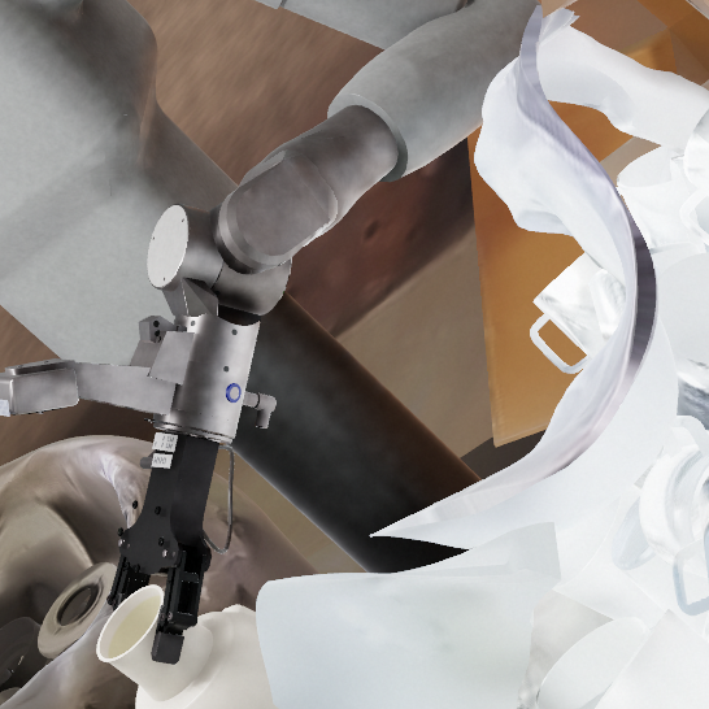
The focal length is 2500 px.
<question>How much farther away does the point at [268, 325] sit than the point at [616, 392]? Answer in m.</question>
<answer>About 0.82 meters.</answer>
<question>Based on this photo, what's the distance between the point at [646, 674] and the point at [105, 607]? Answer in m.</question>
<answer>About 1.14 meters.</answer>
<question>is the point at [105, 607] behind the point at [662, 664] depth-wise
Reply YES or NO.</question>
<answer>YES.</answer>
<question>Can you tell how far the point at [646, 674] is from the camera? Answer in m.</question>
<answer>About 1.48 meters.</answer>
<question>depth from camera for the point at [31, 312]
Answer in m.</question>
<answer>About 2.02 meters.</answer>
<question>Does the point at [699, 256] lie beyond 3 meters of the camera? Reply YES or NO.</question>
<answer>NO.</answer>
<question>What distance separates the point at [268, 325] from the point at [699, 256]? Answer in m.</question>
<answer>About 0.59 meters.</answer>
